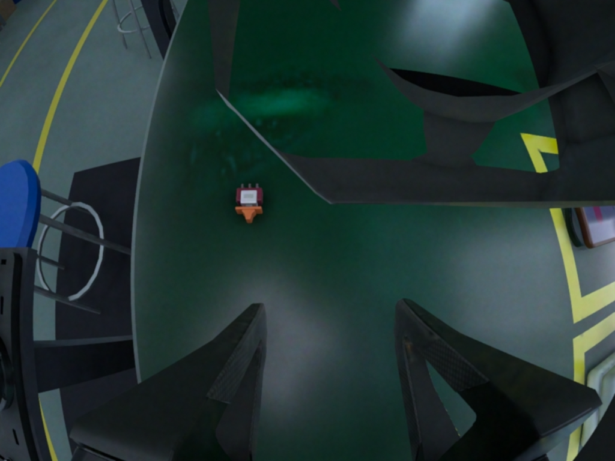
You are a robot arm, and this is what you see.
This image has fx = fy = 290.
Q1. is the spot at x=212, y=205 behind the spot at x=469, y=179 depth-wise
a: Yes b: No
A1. a

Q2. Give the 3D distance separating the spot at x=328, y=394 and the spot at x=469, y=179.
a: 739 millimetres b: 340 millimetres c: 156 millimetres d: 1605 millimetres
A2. c

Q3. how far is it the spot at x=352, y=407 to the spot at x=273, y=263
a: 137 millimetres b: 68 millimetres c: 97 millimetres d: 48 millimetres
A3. c

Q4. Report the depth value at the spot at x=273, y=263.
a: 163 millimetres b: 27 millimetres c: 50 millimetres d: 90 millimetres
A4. a

